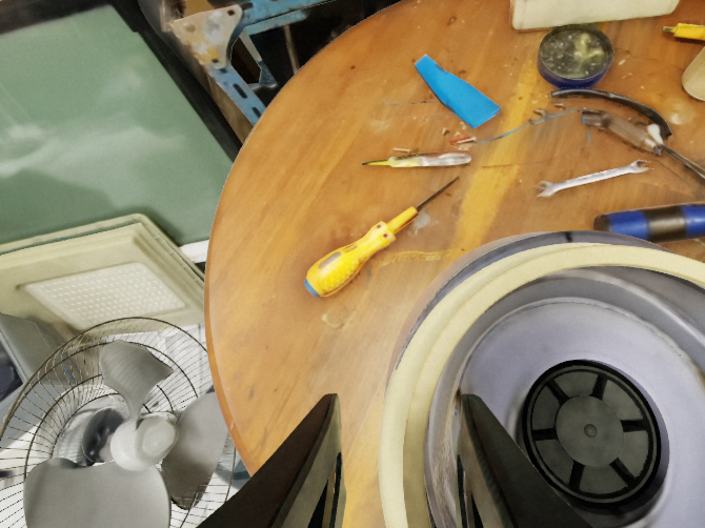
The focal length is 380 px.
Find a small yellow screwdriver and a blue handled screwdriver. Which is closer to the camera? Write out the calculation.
Small yellow screwdriver: at (340, 262), depth ≈ 31.2 cm
Blue handled screwdriver: at (671, 221), depth ≈ 28.0 cm
Depths: 28.0 < 31.2
Answer: blue handled screwdriver
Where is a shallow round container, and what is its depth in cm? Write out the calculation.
Location: (584, 57)
Endpoints: (536, 56), (613, 56)
Span in the image = 613 − 536 = 77 px
Physical span ≈ 6.9 cm
Distance from the camera = focal length × physical span ÷ span in the image = 380 × 6.9 ÷ 77 = 34.1 cm
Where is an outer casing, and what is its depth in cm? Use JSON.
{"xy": [413, 385], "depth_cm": 12.7}
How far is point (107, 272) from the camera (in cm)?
85.3
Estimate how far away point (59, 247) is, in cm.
82.1
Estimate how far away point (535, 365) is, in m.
0.130
